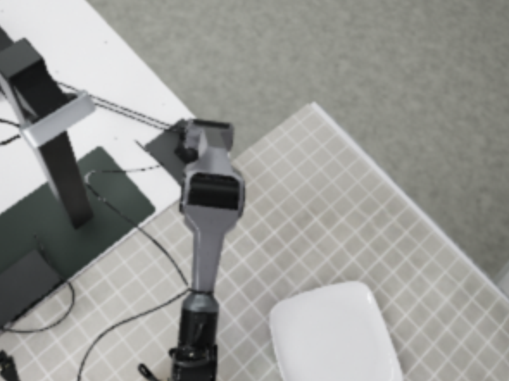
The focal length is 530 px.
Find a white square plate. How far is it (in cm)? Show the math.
Pixel: (335, 321)
Endpoints: (279, 368), (388, 332)
Size in pixels = sqrt((388 - 279)**2 + (368 - 332)**2) = 115 px
True size ~ 23.9 cm
Depth = focal length * true size / size in pixels = 530 * 23.9 / 115 = 110.1 cm
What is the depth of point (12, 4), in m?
1.29
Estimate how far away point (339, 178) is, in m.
1.22
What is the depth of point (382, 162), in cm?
211.4
